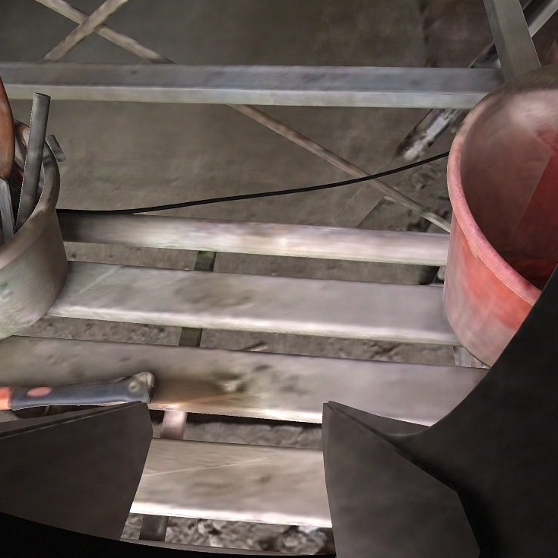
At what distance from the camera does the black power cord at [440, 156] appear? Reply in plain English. Roughly 765 millimeters from the viewpoint.
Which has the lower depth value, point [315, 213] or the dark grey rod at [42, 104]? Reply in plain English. The dark grey rod at [42, 104], by the look of it.
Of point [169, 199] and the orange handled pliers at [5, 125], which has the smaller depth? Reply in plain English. It looks like the orange handled pliers at [5, 125] is nearer.
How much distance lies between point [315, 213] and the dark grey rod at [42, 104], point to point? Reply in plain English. Around 1422 millimeters, point to point.
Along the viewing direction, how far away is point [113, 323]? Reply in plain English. Depth: 1631 millimeters.
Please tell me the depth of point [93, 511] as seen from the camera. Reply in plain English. Roughly 92 millimeters from the viewpoint.
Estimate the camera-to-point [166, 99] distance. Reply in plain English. 949 millimeters.
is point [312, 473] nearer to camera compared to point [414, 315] Yes
